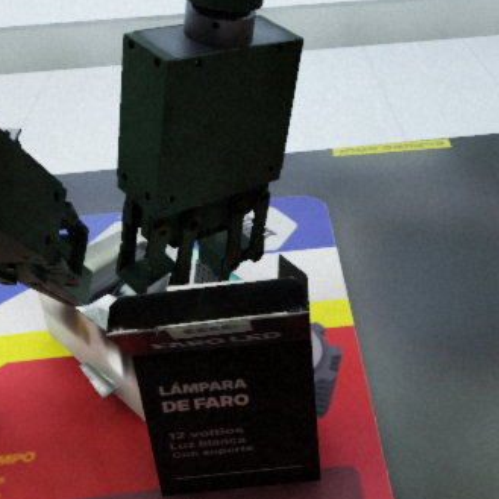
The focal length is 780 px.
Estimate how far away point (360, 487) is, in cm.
44.9
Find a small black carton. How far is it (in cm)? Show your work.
Location: (222, 381)
Opposite edges: (138, 383), (313, 365)
Size in the image = sqrt((313 - 138)^2 + (383 - 365)^2) = 176 px
Actual size ≈ 9.2 cm
Distance from the camera = focal length * actual size / size in the image = 780 * 9.2 / 176 = 40.8 cm
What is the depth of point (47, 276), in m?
0.442
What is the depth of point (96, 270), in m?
0.566
